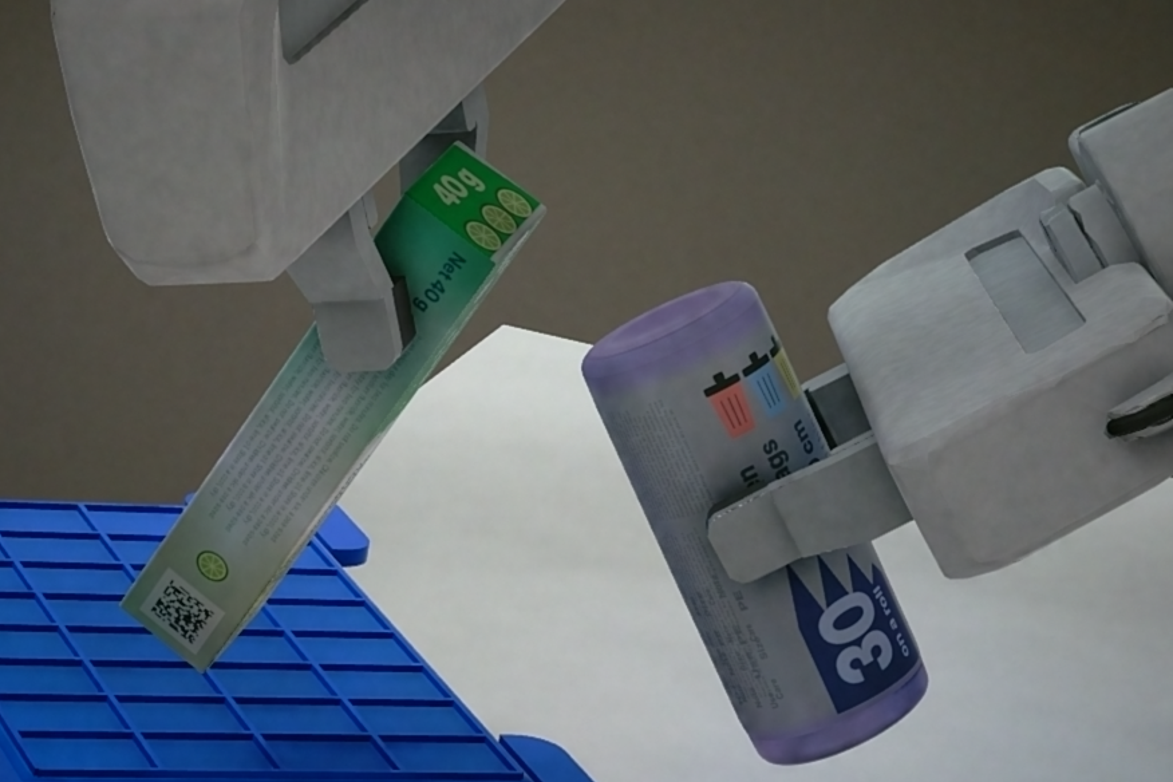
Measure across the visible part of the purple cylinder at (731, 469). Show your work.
True span ≈ 11.8 cm
Edge pixels: (657, 306), (857, 745)
Apparent span = √((857 - 657)² + (745 - 306)²) = 482 px
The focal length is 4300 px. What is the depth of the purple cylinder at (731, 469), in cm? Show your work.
Distance = focal length × true span / apparent span = 4300 × 11.8 / 482 = 105.3 cm
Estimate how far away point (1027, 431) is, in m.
0.953
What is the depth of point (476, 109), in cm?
101.2
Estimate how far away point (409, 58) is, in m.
0.959
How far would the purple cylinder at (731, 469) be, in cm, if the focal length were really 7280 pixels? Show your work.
Distance = focal length × true span / apparent span = 7280 × 11.8 / 482 = 178.2 cm
